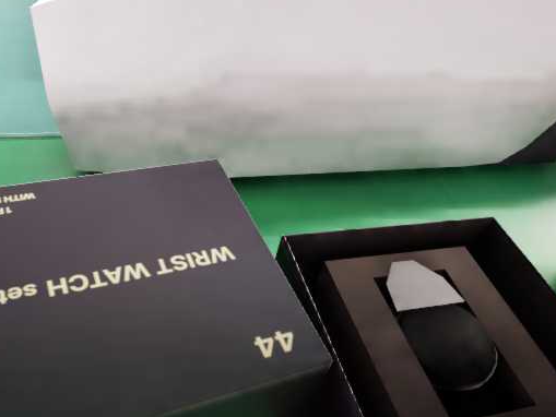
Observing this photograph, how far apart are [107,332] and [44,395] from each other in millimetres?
24

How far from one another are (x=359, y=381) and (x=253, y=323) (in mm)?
45

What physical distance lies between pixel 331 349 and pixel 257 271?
0.114ft

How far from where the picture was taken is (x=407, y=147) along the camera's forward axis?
1.092ft

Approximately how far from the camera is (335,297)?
19.8 centimetres

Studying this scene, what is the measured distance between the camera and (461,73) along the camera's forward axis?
0.29 m

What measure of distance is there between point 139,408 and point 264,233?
161 mm

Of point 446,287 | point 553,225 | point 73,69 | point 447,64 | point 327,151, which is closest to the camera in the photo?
point 446,287

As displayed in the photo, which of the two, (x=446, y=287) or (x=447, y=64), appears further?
(x=447, y=64)

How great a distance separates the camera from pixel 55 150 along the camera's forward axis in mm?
311

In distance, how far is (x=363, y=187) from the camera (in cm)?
33.9

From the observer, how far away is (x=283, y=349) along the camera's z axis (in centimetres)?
16.2

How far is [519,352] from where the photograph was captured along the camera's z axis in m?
0.19

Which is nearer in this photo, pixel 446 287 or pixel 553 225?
pixel 446 287

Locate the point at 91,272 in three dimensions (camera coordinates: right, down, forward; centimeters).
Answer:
(-5.7, 2.0, 16.9)

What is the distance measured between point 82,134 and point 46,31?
5.1 cm

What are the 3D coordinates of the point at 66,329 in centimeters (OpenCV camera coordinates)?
(-5.9, 3.4, 15.3)

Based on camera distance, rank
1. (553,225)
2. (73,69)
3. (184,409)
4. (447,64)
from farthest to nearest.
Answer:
(553,225)
(447,64)
(73,69)
(184,409)

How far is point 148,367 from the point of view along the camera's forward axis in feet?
0.49

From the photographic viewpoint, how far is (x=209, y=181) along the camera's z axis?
0.21m

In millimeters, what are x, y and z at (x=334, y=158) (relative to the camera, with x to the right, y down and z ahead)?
(33, -29, 323)

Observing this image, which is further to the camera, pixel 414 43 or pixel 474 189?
pixel 474 189

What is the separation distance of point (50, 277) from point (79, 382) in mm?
37
